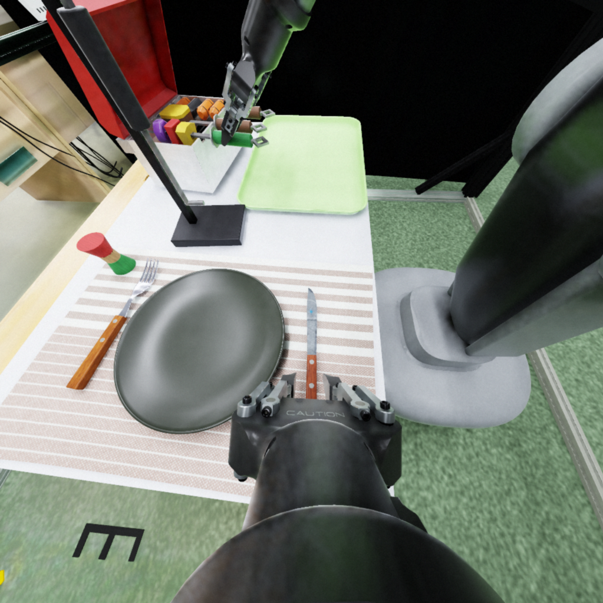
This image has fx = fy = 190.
(1) how far between the light green tray at <304, 153> and the hourglass-shaped block at <98, 243>
(Unit: cm)
Solution: 45.5 centimetres
(2) For this photo, is the light green tray at <304, 153> or the point at <155, 531> closer to the camera?
Solution: the light green tray at <304, 153>
(3) Which one is more distant from the lens: the point at <534, 25> or the round dark plate at <164, 369>?
Solution: the point at <534, 25>
(4) Determine whether the green-handled utensil at <240, 140> is located at a distance greater than 16 centimetres from the camera. Write 1 for yes and 0 for no.
Solution: 1
(5) What's the distance from my viewpoint to the steak knife at <313, 357> (cm)?
Solution: 24.2 centimetres
(6) Where along the depth axis is the hourglass-shaped block at <98, 243>, counting from the camera (cm)?
Solution: 26.8 centimetres
(7) For this image, is the camera closer to the fork at <79, 380> or not, when compared with the point at <301, 39>? Write 1 for yes and 0 for no.
Solution: 1
(8) Camera-wise, the point at <139, 13> or the point at <103, 571>, which is closer?
Solution: the point at <139, 13>
